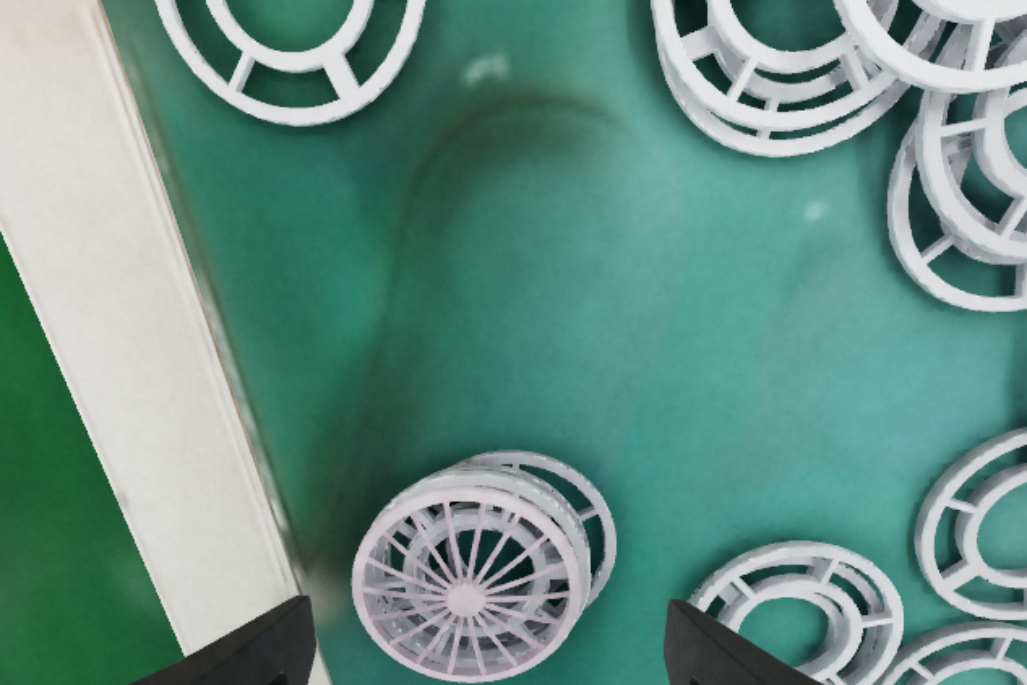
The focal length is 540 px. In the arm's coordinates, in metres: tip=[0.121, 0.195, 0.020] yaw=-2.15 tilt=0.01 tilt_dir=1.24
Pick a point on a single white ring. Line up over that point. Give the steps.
Single white ring: pixel (333, 111)
Going straight down, the gripper lands at: (488, 597)
Offset right in the picture ≈ -0.030 m
Offset up in the picture ≈ 0.101 m
Picture right, in the arm's axes = (cos(yaw), sin(yaw)) = (cos(-2.15), sin(-2.15)) = (-0.547, -0.837)
Picture up, in the arm's axes = (-sin(yaw), cos(yaw)) = (0.837, -0.547)
Move = offset right * picture right + offset up * picture up = -0.030 * (-0.547, -0.837) + 0.101 * (0.837, -0.547) = (0.101, -0.030) m
New position = tip + move = (0.121, 0.195) + (0.101, -0.030) = (0.222, 0.165) m
Length of the move = sqrt(0.101^2 + (-0.030)^2) = 0.105 m
Lined up to begin with (within 0.02 m)? 0.105 >= 0.02, so no
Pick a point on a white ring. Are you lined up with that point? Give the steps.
White ring: pixel (597, 507)
Going straight down, the gripper lands at: (488, 597)
Offset right in the picture ≈ 0.026 m
Offset up in the picture ≈ 0.013 m
Picture right, in the arm's axes = (cos(yaw), sin(yaw)) = (cos(-2.15), sin(-2.15)) = (-0.547, -0.837)
Picture up, in the arm's axes = (-sin(yaw), cos(yaw)) = (0.837, -0.547)
Move = offset right * picture right + offset up * picture up = 0.026 * (-0.547, -0.837) + 0.013 * (0.837, -0.547) = (-0.003, -0.029) m
New position = tip + move = (0.121, 0.195) + (-0.003, -0.029) = (0.118, 0.166) m
Length of the move = sqrt((-0.003)^2 + (-0.029)^2) = 0.029 m
Lined up (within 0.02 m)? 0.029 >= 0.02, so no
